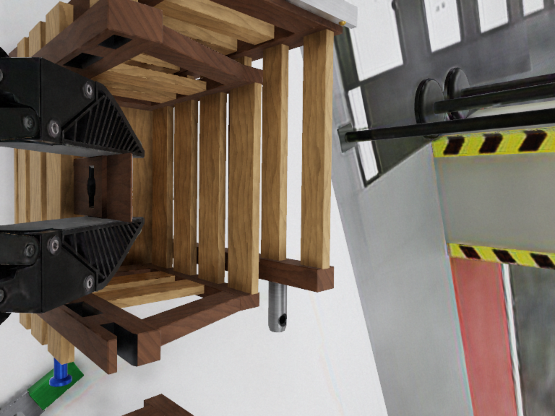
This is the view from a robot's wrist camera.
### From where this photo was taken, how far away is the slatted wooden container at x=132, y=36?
148 mm

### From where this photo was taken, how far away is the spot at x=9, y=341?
309 mm

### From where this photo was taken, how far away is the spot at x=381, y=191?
2038 mm

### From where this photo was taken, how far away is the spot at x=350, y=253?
1883 mm

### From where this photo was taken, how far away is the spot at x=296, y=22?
207 mm

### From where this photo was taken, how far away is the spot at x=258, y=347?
482 mm

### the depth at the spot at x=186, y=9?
197 mm

